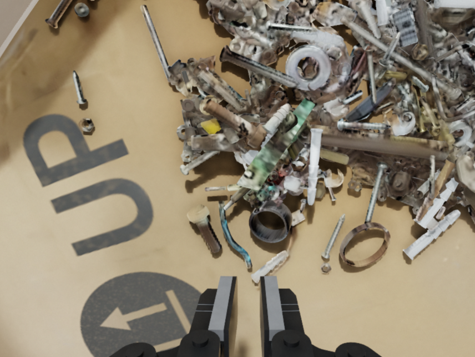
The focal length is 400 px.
Measured in the wrist cam image, the dark pipe socket located at (261, 231)'s vertical distance from the end effector's aim line is 0.4 centimeters up.
Getting the TCP in line with the white wall plug located at (314, 158) takes 3.3 centimeters to the right and 4.9 centimeters up.
The up/down move of the end effector in its own frame that lines it up with the surface at (325, 151) is 5.0 centimeters up.
The alignment correction needed for the surface at (372, 164) in the gripper's frame is 6.8 centimeters to the right and 4.1 centimeters up.
Aligning the TCP with the surface at (325, 151) requires a shift to the right.
